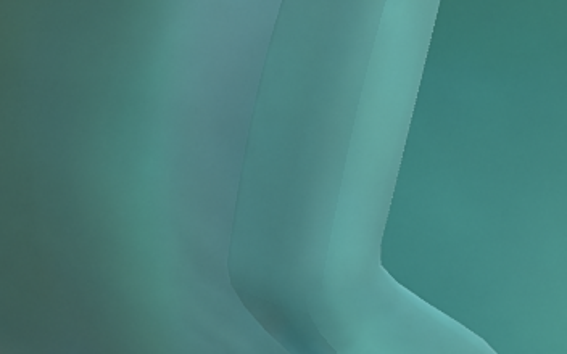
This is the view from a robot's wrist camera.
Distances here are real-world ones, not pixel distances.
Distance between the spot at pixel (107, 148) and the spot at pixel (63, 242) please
Approx. 1.4 cm.
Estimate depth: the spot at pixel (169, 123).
Approx. 9.0 cm.
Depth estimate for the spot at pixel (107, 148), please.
Approx. 9.7 cm.
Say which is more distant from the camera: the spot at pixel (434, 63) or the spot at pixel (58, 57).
The spot at pixel (434, 63).
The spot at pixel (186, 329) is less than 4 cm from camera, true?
Nope.
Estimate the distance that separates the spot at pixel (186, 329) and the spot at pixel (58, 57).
Approx. 3.5 cm.
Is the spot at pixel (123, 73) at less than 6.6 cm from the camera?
Nope.
